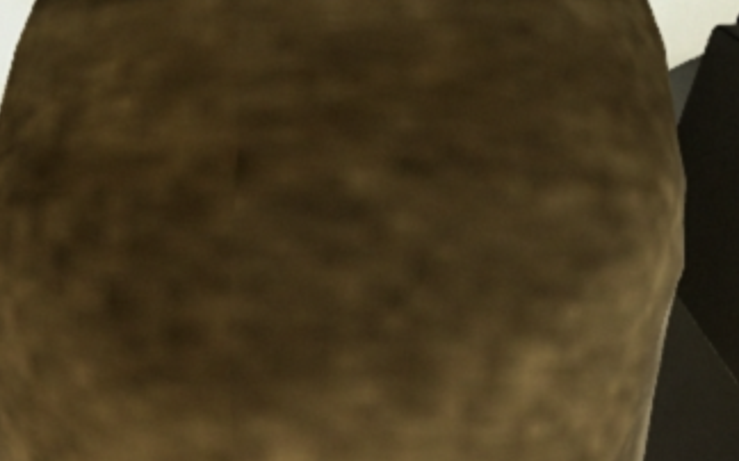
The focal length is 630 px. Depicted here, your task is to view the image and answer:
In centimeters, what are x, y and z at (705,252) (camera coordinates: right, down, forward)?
(3.3, 0.2, 6.5)

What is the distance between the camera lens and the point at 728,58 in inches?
2.40

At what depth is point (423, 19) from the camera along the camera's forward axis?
3.7 cm

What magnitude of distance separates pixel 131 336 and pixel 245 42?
0.018 m

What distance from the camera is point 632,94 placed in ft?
0.135

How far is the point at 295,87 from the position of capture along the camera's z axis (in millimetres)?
35

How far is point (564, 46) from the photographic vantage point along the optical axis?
3.9cm

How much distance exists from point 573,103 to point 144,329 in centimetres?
2.8

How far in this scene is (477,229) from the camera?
3.6cm

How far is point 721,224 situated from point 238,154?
1.96 inches

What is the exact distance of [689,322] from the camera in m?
0.163

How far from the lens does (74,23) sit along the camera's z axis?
0.134ft

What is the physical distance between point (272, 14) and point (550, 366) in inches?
1.07

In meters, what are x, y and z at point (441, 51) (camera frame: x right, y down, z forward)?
(0.004, -0.010, 0.037)
